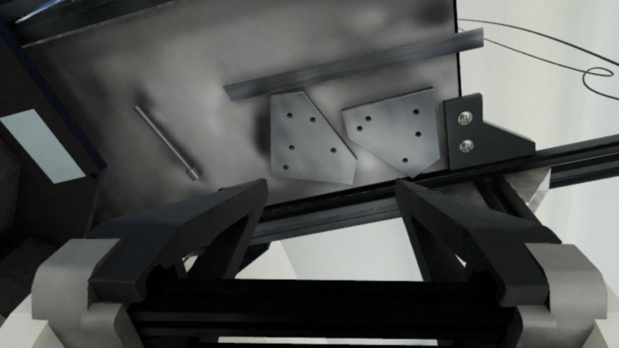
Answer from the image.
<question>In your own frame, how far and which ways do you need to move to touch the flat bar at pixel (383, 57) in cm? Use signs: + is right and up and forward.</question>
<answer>(3.0, 5.1, 5.8)</answer>
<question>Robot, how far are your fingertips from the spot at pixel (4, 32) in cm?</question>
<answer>16.6</answer>
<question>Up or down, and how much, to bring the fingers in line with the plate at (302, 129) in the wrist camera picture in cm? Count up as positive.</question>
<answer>0.6</answer>
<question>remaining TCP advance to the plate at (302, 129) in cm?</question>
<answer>5.5</answer>
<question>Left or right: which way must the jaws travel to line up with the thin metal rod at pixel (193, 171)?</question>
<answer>left</answer>
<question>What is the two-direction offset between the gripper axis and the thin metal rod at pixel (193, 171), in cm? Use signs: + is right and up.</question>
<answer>(-9.9, -2.6)</answer>
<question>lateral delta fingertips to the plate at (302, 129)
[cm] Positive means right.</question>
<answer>-2.1</answer>
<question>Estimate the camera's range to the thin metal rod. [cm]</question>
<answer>22.2</answer>
